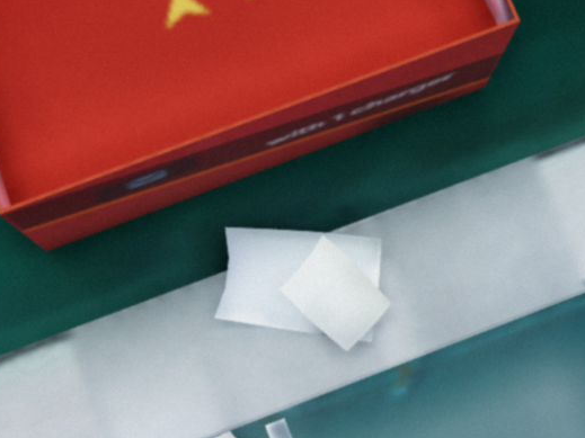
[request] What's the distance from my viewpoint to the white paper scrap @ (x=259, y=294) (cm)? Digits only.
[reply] 30.6
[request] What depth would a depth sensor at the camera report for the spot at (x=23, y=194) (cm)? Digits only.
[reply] 28.3
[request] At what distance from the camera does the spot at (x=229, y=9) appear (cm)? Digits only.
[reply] 29.8
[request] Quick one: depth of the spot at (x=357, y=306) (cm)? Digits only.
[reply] 30.3
